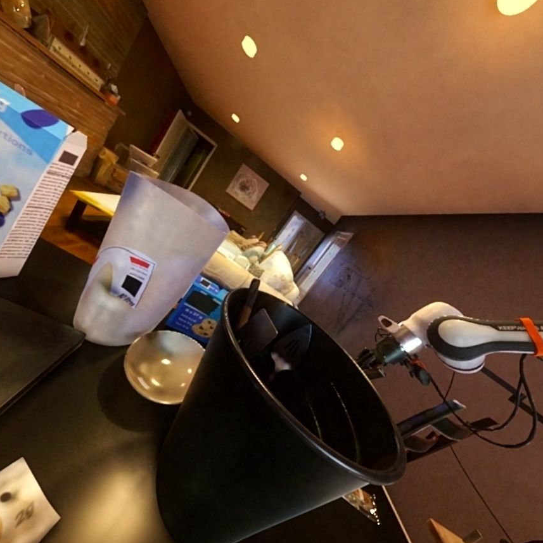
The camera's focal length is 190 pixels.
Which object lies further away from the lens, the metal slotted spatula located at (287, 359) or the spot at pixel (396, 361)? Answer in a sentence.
It's the spot at pixel (396, 361).
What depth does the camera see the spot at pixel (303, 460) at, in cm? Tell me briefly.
15.1 cm or so.
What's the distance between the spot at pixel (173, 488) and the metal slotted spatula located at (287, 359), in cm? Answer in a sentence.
That's roughly 23.2 cm.
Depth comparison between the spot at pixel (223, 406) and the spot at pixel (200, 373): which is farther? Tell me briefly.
Looks like the spot at pixel (200, 373).
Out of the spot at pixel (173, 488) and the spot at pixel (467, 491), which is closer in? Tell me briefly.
Closer: the spot at pixel (173, 488)
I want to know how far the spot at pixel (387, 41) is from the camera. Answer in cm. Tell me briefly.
Looks like 122.3 cm.
